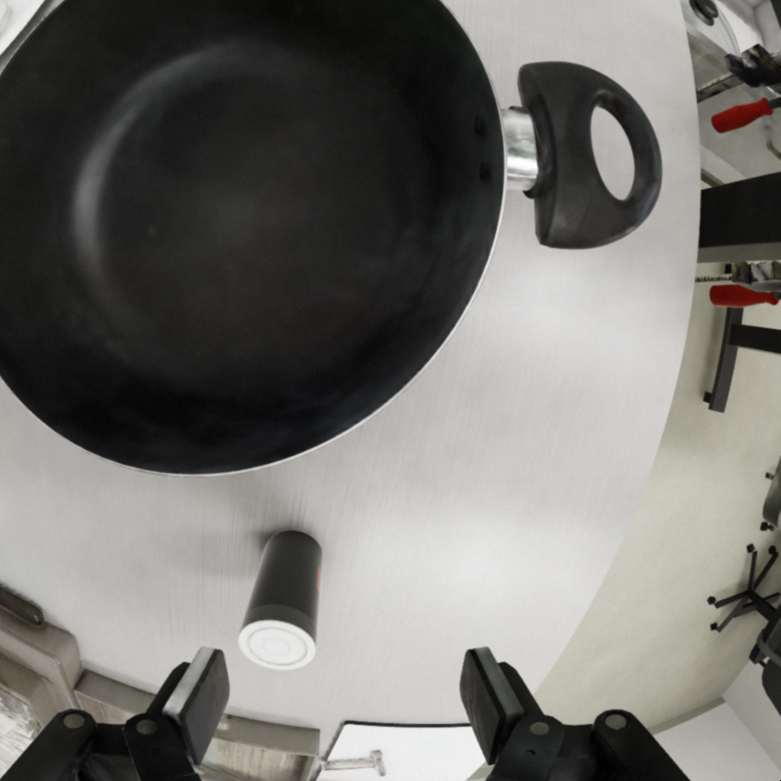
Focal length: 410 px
Sighting down the gripper, is the small black jar at x=301, y=585 within 1 cm of that line? Format: JSON Answer: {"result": false}
What is the gray tray at x=24, y=682's position relative to the fingertips, in the tool frame? Use centimeters. Format: JSON Use signs: + is left and up and forward. Answer: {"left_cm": 32.5, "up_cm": -21.1, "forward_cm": 13.5}
left or right of the jaws: the black pot at x=185, y=161
Format: JSON Answer: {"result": "left"}
Is 10 cm more than the distance from the fingertips to the spot at pixel x=592, y=434? Format: JSON Answer: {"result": false}
To aim at the black pot at x=185, y=161, must I shift up or down in what my camera sees? Format: JSON Answer: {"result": "up"}
How far apart are the fingertips and the spot at pixel x=619, y=169? Use centimeters. Format: JSON Answer: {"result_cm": 32.2}
Should the end effector go left or right so it's aligned with the spot at pixel x=444, y=589? Format: JSON Answer: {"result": "right"}
